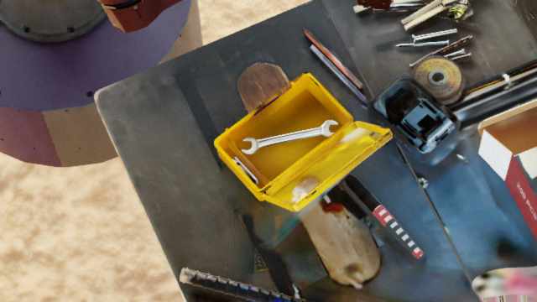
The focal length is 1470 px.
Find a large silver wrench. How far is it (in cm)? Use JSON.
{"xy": [275, 141], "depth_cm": 209.4}
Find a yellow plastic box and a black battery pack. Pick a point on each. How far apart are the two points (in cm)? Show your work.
Yellow plastic box: pixel (284, 185), depth ~ 202.7 cm
Black battery pack: pixel (423, 127), depth ~ 206.0 cm
Offset in the image plane ~ 21.2 cm
Depth offset = 206.0 - 202.7 = 3.3 cm
Distance = sqrt(offset in the image plane**2 + depth offset**2) = sqrt(21.2**2 + 3.3**2) = 21.5 cm
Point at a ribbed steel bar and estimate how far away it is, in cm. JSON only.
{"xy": [232, 286], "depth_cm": 198.6}
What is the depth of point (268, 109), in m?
2.097
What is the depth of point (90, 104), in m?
2.808
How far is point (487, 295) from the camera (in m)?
1.978
